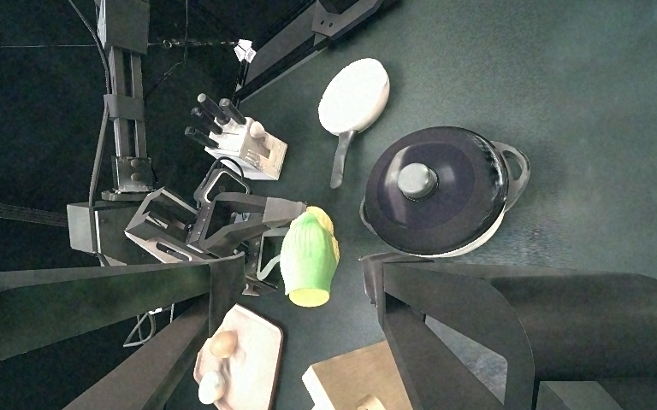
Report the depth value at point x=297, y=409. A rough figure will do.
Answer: 30 centimetres
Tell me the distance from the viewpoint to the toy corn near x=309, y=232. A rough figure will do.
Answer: 15 centimetres
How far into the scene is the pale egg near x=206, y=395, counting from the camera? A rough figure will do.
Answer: 36 centimetres
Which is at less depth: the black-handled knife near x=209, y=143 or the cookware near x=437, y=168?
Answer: The cookware
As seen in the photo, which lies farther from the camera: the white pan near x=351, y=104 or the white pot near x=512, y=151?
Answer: The white pan
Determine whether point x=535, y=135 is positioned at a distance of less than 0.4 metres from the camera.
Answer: Yes
